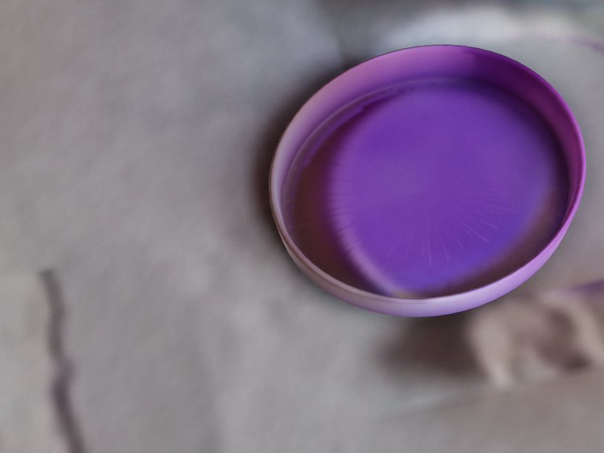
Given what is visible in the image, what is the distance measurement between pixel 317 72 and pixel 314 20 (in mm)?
21

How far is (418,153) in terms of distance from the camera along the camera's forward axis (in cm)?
42.7

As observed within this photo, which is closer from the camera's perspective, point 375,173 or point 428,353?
point 428,353

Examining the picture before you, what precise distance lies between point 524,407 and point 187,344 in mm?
102

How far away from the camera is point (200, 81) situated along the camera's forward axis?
44.6cm

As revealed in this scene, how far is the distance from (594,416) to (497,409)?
0.028 m

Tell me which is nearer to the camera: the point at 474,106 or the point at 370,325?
the point at 370,325

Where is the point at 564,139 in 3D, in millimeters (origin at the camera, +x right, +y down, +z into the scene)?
(82, -27, 419)

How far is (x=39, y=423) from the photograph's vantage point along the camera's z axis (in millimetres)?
397

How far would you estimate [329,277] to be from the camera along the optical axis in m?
0.396

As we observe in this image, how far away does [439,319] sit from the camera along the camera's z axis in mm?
404

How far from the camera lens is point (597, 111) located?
1.417ft

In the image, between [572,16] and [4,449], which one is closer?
[4,449]

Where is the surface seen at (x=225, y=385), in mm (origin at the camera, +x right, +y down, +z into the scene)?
(-23, 47, 399)

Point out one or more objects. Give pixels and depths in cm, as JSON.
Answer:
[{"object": "purple lid", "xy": [405, 211], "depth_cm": 41.8}]

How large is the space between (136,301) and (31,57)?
0.327 ft

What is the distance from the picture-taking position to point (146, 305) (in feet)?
1.350

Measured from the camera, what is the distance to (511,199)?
0.418 meters
